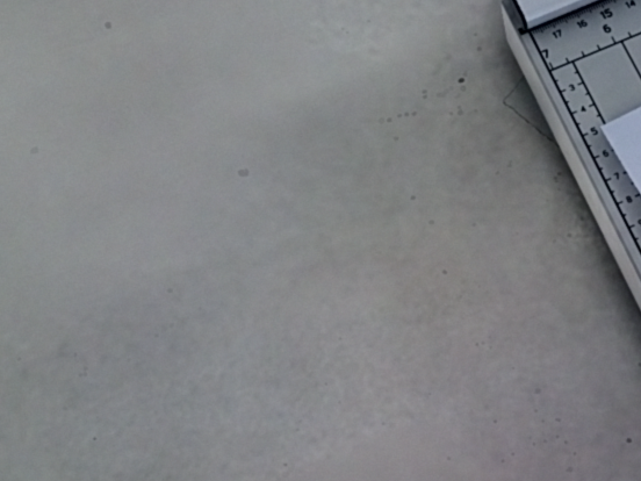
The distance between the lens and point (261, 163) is 21 inches.
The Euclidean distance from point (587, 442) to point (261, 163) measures 7 inches.
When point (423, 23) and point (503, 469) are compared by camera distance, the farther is point (423, 23).
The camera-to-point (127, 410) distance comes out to 20 inches.
